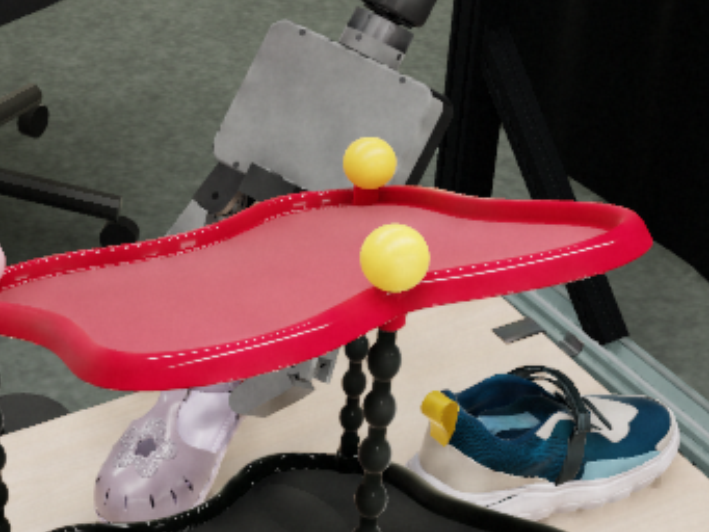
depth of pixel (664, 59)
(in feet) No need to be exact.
9 ft
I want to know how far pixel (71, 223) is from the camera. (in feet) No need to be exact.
9 ft
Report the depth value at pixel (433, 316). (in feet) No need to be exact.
5 ft
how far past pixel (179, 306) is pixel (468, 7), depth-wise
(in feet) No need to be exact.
5 ft
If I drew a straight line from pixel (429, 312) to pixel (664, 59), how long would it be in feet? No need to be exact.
4 ft
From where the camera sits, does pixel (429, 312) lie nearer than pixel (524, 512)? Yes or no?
no
